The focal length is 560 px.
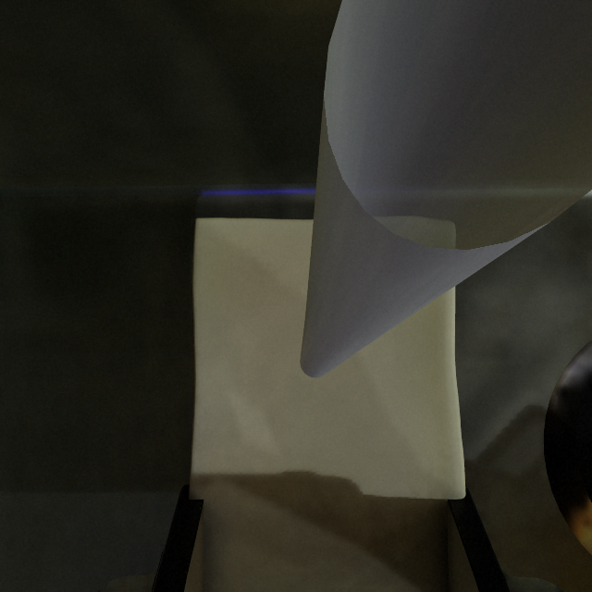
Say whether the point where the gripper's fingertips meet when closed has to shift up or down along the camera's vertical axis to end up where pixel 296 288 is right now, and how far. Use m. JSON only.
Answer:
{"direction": "up", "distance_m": 0.057}

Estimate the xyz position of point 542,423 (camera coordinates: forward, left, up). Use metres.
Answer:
(0.214, -0.094, -0.049)

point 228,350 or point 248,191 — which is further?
point 248,191

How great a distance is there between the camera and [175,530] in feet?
0.407

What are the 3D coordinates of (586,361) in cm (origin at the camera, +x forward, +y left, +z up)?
(21.7, -11.3, -2.5)

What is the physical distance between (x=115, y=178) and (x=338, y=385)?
0.417 ft

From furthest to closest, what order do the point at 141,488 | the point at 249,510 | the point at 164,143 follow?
the point at 141,488 > the point at 164,143 > the point at 249,510

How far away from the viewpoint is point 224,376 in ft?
0.453

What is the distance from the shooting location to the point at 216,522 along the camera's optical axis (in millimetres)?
133

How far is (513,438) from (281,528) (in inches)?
4.62

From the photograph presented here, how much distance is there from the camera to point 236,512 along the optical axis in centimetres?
13.3

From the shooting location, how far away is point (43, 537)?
20.4 cm

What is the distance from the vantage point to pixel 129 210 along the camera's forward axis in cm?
22.6

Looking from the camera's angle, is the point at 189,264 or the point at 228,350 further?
the point at 189,264

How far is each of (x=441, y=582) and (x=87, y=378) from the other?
14.6 cm

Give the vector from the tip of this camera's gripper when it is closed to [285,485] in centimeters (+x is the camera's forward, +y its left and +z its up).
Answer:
(-1.4, 1.0, 0.9)

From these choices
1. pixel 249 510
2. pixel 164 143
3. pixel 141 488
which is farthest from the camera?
pixel 141 488

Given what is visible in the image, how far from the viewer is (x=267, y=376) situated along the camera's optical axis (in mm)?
139

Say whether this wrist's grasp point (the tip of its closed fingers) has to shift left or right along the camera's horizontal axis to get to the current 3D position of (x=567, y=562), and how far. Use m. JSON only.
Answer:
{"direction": "right", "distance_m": 0.092}

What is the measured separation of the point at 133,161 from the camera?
19.8 cm

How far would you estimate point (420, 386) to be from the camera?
0.138 metres

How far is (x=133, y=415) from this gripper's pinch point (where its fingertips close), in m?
0.094

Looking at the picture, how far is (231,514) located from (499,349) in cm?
13.1

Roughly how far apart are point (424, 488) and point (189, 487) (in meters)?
0.057

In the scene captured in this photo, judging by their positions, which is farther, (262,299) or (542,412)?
(542,412)

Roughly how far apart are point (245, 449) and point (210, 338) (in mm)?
28

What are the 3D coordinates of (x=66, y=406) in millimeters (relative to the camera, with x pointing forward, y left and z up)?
(213, 87, -42)
